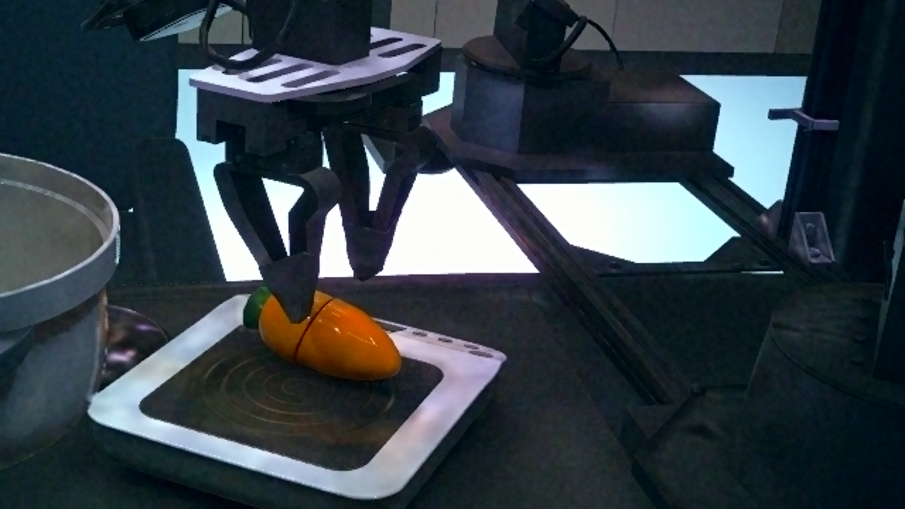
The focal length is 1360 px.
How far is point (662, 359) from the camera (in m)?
0.742
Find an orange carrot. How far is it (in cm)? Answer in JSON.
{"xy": [347, 330], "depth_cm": 63.6}
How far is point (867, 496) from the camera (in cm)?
54.0
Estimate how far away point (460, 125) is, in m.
1.041
